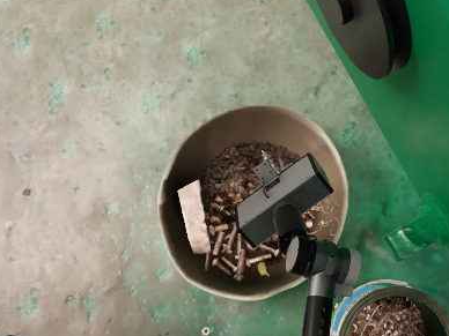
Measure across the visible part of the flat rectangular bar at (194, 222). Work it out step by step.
Physical size ≈ 12.5 cm
Endpoints: (188, 184), (200, 253)
Size in the image = sqrt((200 - 188)^2 + (253 - 184)^2) = 70 px
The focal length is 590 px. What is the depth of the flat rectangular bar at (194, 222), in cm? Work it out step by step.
Distance from the camera = focal length * physical size / size in the image = 590 * 12.5 / 70 = 105.4 cm
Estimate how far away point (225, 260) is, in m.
1.052
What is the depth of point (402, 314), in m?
1.069
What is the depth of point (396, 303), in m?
1.060
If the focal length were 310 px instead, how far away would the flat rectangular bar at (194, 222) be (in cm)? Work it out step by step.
Distance from the camera = focal length * physical size / size in the image = 310 * 12.5 / 70 = 55.4 cm
